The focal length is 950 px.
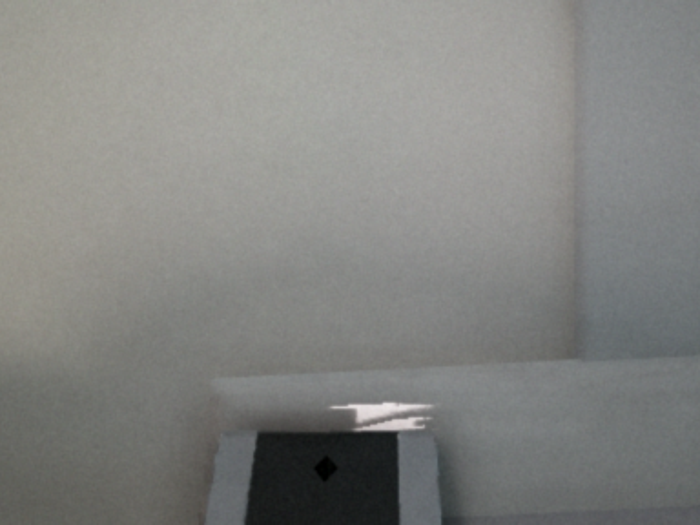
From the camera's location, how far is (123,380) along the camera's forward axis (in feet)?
0.443

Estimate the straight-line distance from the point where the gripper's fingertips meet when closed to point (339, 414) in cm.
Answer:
0.6

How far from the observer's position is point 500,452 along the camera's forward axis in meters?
0.133

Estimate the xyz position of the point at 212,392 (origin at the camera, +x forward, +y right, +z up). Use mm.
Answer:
(133, -19, -18)

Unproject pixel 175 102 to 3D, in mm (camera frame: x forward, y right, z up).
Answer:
(125, -23, 21)

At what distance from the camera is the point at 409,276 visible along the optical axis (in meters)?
0.130

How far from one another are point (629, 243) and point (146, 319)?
0.067 meters

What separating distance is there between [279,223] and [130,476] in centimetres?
4.4

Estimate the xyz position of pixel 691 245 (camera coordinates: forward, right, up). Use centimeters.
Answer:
(12.6, 4.6, 0.2)

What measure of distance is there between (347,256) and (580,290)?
3.2 cm

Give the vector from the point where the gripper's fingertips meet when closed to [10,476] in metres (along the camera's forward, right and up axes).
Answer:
(0.004, -0.047, -0.004)

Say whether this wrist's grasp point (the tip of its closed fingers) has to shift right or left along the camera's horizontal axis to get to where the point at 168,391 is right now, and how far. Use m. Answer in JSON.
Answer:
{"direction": "left", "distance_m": 0.023}

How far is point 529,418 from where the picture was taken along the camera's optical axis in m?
0.132

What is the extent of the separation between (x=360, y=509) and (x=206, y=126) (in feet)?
0.174

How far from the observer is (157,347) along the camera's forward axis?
13.4 cm

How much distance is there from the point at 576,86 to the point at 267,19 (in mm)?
41

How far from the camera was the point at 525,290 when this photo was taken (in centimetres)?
13.0

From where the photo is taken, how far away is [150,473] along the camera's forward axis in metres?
0.138

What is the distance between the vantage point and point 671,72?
120mm

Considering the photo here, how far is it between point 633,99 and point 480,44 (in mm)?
21

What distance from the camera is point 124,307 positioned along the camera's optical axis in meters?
0.132
